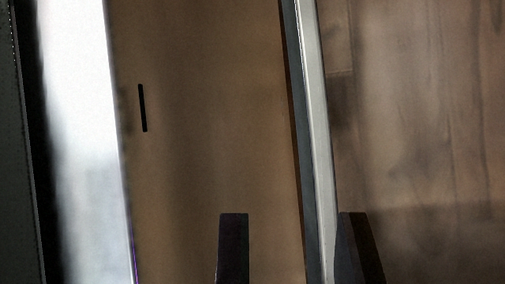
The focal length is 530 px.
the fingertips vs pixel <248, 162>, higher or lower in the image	Lower
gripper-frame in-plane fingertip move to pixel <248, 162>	1 cm left / 10 cm down
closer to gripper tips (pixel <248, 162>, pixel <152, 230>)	Pixel <152, 230>
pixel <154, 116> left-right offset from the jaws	4 cm left
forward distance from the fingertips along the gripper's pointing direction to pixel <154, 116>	5 cm
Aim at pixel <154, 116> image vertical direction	Up
